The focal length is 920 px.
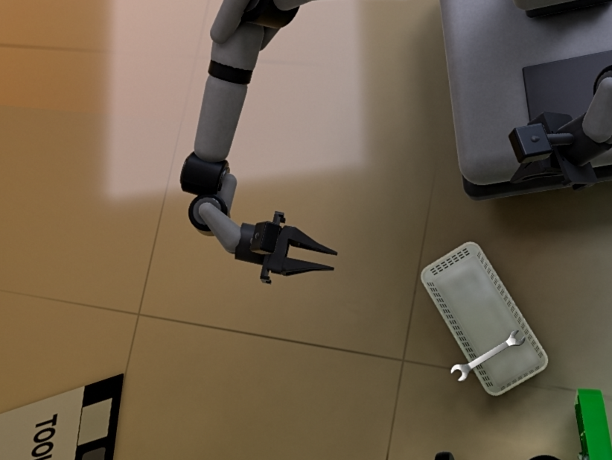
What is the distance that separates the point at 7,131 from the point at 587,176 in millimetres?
1524

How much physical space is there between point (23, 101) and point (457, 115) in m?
1.13

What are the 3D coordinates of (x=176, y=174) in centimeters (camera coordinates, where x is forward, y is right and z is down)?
(205.5, -28.9, -12.3)

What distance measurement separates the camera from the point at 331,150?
194.4 cm

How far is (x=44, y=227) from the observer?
2141 mm

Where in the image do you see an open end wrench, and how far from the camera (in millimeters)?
(511, 338), 1718 millimeters

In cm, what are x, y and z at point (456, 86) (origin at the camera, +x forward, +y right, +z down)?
(167.8, 27.7, -26.3)

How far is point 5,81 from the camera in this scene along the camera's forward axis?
2273 millimetres

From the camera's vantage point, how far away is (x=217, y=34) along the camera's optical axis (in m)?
1.29

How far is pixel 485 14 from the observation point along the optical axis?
5.520 ft

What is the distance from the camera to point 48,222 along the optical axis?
2139 millimetres

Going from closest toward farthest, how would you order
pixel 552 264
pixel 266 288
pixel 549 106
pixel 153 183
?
1. pixel 549 106
2. pixel 552 264
3. pixel 266 288
4. pixel 153 183

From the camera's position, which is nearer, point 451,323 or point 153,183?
point 451,323

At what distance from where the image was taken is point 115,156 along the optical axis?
6.953 ft

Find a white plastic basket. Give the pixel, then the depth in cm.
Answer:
[493,322], 175.2 cm

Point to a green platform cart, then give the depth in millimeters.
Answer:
(584,414), 1211 millimeters

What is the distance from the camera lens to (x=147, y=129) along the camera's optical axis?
2107 mm

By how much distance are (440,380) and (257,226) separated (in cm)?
65.4

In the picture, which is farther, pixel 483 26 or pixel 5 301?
pixel 5 301

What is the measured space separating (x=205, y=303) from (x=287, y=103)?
469 millimetres
